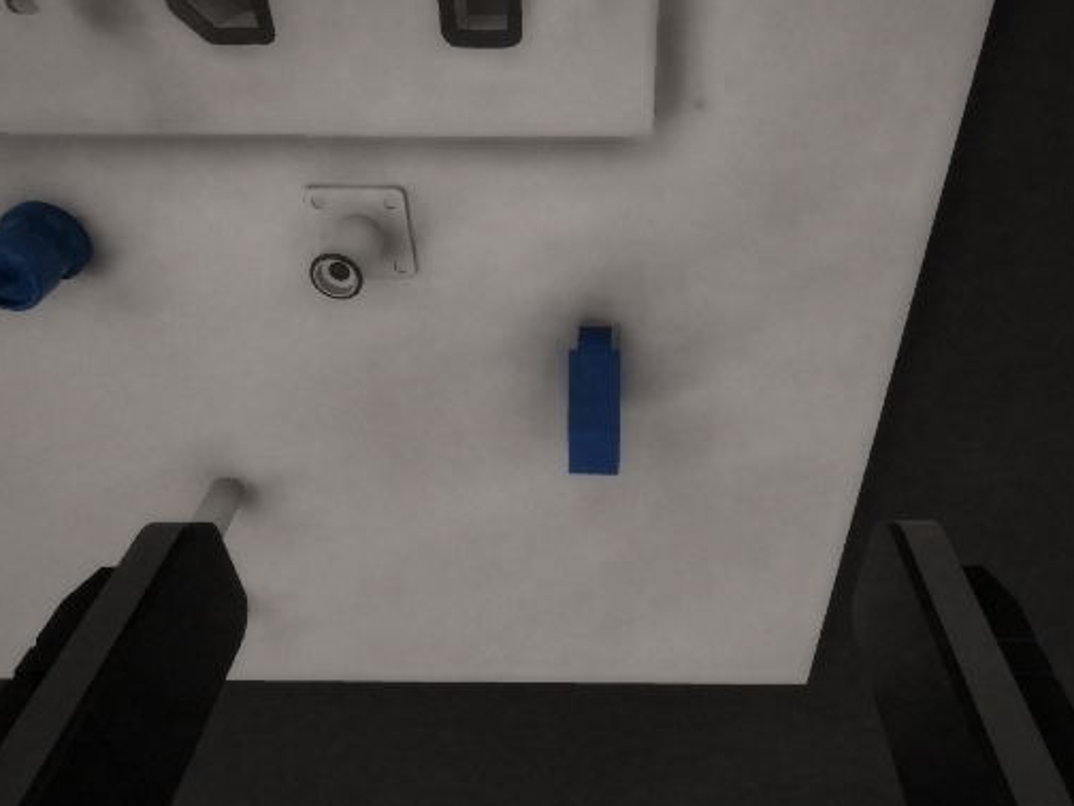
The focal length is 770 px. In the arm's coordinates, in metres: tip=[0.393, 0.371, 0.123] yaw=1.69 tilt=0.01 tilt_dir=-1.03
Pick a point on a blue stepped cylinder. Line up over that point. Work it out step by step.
Blue stepped cylinder: pixel (26, 271)
Spot straight below the gripper: (566, 333)
Error right in the image ≈ -0.088 m
Error up in the image ≈ 0.020 m
Image right, in the arm's axes = (cos(yaw), sin(yaw)) = (cos(1.69), sin(1.69)) = (-0.119, 0.993)
Image up, in the arm's axes = (-sin(yaw), cos(yaw)) = (-0.993, -0.119)
Move = error right × image right + error up × image up = -0.088 × (-0.119, 0.993) + 0.020 × (-0.993, -0.119) = (-0.009, -0.090) m
Target = tip + move = (0.393, 0.371) + (-0.009, -0.090) = (0.384, 0.281) m
Distance to move = √((-0.009)² + (-0.090)²) = 0.090 m
Lined up already (within 0.02 m)? 0.090 ≥ 0.02, so no
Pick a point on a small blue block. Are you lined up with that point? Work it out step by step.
Small blue block: pixel (599, 438)
Spot straight below the gripper: (566, 333)
Error right in the image ≈ 0.007 m
Error up in the image ≈ -0.004 m
Image right, in the arm's axes = (cos(yaw), sin(yaw)) = (cos(1.69), sin(1.69)) = (-0.119, 0.993)
Image up, in the arm's axes = (-sin(yaw), cos(yaw)) = (-0.993, -0.119)
Move = error right × image right + error up × image up = 0.007 × (-0.119, 0.993) + (-0.004) × (-0.993, -0.119) = (0.003, 0.007) m
Target = tip + move = (0.393, 0.371) + (0.003, 0.007) = (0.396, 0.378) m
Distance to move = √(0.003² + 0.007²) = 0.008 m
Lined up (within 0.02 m)? 0.008 < 0.02, so yes
